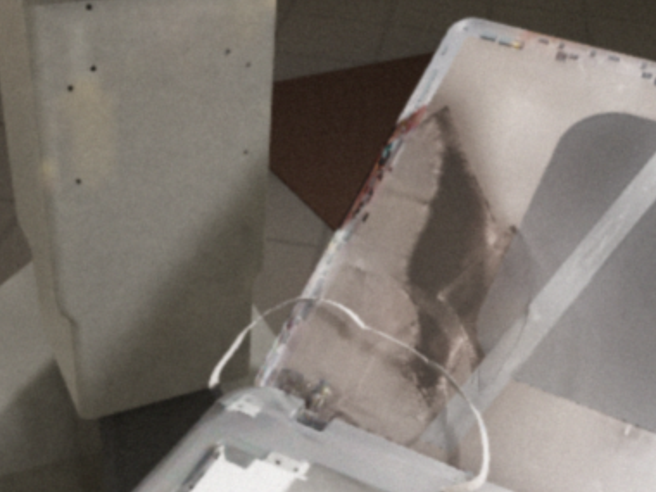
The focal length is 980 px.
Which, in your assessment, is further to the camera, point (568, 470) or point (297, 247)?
point (297, 247)

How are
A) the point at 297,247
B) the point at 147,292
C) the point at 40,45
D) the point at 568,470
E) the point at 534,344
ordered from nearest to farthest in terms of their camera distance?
the point at 568,470
the point at 534,344
the point at 40,45
the point at 147,292
the point at 297,247

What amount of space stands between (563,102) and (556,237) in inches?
3.20

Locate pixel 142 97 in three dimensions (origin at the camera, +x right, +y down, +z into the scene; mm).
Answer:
(-137, -109, 728)

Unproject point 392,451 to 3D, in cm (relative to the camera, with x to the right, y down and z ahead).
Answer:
(2.7, 8.5, 40.3)

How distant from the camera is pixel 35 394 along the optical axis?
1089 mm

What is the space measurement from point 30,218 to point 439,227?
0.466 meters

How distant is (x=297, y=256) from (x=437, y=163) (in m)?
1.586

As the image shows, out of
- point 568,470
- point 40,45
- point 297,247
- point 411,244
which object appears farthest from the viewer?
point 297,247

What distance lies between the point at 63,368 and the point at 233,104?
31.6 cm

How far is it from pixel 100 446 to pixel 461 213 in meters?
0.579

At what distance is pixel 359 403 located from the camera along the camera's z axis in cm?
43.6

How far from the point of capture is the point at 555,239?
1.522ft

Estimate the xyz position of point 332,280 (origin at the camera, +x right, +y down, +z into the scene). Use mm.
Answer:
(2, 17, 471)

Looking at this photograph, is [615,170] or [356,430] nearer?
[356,430]

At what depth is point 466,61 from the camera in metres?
0.530

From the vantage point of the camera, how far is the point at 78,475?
45.00 inches

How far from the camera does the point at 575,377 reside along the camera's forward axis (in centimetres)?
42.6

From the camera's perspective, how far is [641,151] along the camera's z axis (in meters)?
0.482

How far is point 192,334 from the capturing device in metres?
0.877

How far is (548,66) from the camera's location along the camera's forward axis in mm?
519

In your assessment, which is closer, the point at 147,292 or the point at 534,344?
the point at 534,344

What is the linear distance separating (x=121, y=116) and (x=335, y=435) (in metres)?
0.396
